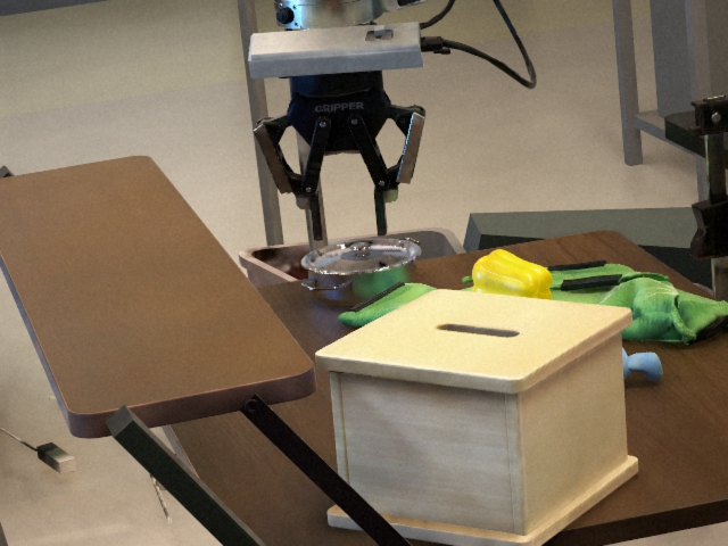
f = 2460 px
### Would the silver pot lid at <349, 258> be farther from the viewpoint than the wooden box at <440, 438>? True or false?
true

### Now determine: the surface at <420, 514> or the surface at <139, 505>, which is farther from the camera?
the surface at <139, 505>

### Looking at this photo, what's the depth of the surface at <609, 429> (m)?
1.6 meters

### Guess how far the surface at <364, 2> is from the lens. I need it in m.
1.9 meters

### I want to know how far the surface at <493, 402> is from the camera. I need it in m.
1.5 meters

### Estimate how far from the lens the surface at <589, 377> is. I need it in m.
1.5 meters

